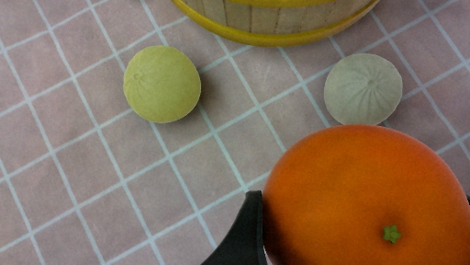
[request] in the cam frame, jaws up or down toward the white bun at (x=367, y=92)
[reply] up
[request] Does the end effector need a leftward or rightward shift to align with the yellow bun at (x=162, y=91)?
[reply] left
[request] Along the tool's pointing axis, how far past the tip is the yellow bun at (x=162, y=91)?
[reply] approx. 7.4 centimeters
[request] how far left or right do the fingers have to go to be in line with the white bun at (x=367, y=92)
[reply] right: 3.5 centimeters
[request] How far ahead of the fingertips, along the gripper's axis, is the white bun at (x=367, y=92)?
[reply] approx. 7.0 centimeters
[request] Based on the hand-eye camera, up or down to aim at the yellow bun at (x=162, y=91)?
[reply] up
